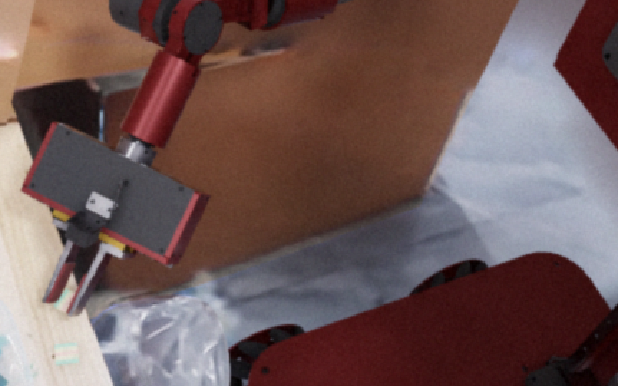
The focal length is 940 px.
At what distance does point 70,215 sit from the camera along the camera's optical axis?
878mm

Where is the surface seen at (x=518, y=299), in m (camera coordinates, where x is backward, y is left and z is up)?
(-1.495, -0.332, -0.168)

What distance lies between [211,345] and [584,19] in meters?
0.90

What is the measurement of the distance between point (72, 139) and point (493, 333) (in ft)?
2.65

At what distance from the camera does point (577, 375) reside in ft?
4.50

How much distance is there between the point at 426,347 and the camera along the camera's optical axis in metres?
1.42

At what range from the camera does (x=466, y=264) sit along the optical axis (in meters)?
1.70

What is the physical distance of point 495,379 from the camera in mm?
1408

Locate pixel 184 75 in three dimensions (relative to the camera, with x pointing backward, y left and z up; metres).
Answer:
(-0.874, 0.116, 0.110)

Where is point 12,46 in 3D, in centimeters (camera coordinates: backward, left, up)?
(-97.2, 30.9, 15.2)

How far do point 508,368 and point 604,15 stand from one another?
0.80m

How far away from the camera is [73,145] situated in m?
0.88

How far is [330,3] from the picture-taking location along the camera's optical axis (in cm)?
105.6

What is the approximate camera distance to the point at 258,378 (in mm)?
1349

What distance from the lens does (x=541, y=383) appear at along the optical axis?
1400 mm
